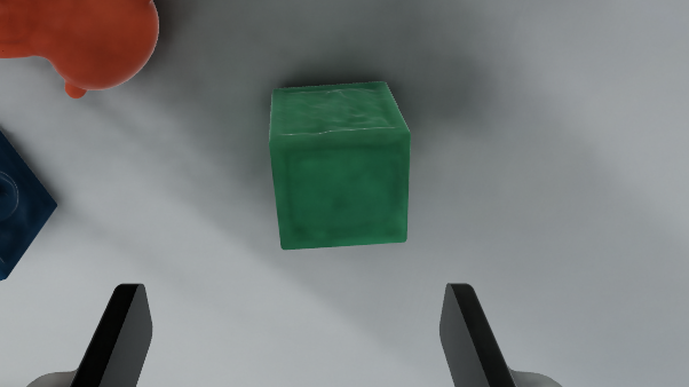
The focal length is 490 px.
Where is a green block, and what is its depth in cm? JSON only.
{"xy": [340, 170], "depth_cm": 19.1}
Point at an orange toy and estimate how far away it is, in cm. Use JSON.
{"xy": [90, 41], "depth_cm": 18.4}
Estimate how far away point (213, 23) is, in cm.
21.9
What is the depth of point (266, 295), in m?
0.295
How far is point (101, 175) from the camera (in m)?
0.255
